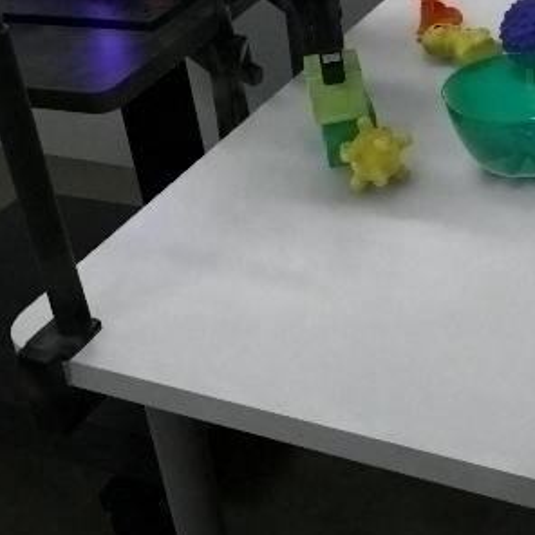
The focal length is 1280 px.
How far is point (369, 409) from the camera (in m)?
0.954
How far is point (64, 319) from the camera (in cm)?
107.0
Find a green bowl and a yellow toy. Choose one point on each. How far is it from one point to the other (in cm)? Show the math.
Green bowl: at (532, 125), depth ≈ 115.9 cm
Yellow toy: at (376, 147), depth ≈ 122.2 cm
Difference in the image plane ≈ 14.0 cm
Depth difference = 122.2 - 115.9 = 6.3 cm
Straight-line distance = √(difference in the image plane² + depth difference²) = √(14.0² + 6.3²) = 15.4 cm
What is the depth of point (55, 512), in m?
1.820
